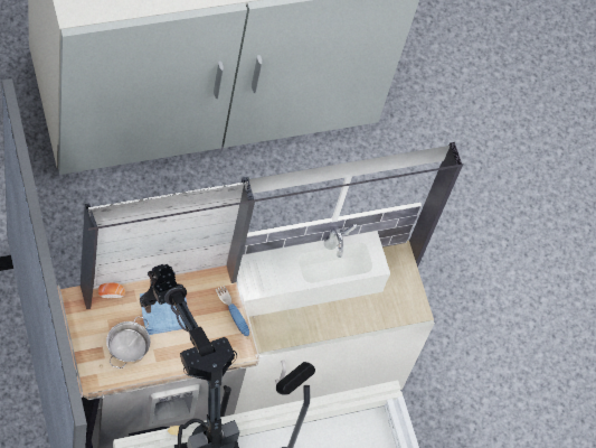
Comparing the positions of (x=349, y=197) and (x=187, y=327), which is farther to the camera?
(x=349, y=197)

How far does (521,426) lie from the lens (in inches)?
180.10

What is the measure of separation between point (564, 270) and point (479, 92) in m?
0.590

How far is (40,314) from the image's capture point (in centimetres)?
394.3

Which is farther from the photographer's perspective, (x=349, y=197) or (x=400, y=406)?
(x=349, y=197)

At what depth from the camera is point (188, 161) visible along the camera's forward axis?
4.802 metres

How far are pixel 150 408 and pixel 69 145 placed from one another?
32.10 inches

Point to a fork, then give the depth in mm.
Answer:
(244,325), 4004 mm

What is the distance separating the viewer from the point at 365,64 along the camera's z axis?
15.006 ft

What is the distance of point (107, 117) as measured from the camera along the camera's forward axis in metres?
4.475

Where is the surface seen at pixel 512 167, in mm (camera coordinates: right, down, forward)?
(602, -158, 4929)

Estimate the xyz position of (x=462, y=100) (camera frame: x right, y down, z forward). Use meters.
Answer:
(0.468, -0.352, 5.009)

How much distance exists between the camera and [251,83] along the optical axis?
450.9cm

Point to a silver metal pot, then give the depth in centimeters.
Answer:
(133, 346), 395.9 centimeters

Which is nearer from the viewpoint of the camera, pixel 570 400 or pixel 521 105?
pixel 570 400

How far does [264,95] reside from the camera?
4.585 metres

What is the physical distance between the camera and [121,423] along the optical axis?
4172 mm

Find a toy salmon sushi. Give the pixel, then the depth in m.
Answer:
(104, 292), 3.985 m

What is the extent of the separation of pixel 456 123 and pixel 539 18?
46.2 cm

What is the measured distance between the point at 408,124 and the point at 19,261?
4.060 ft
